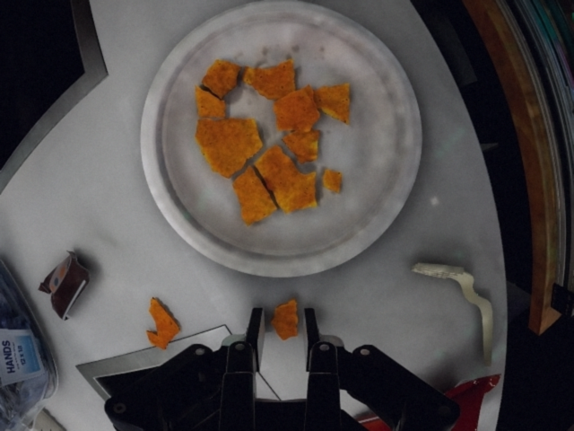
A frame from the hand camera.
Q1. wrist cam says up or down from the tool axis for the spot at pixel (x=571, y=292)?
a. down b. up
A1. a

Q2. In this picture, the spot at pixel (x=571, y=292) is left of the gripper or right?
a. right b. left
A2. a

Q3. which way in the cam pic up or down so the jaws face the spot at pixel (x=515, y=86)
a. up b. down
A3. a

Q4. What's the depth of the spot at pixel (x=571, y=292) in this frame?
a. 18 centimeters b. 28 centimeters c. 43 centimeters
A4. a

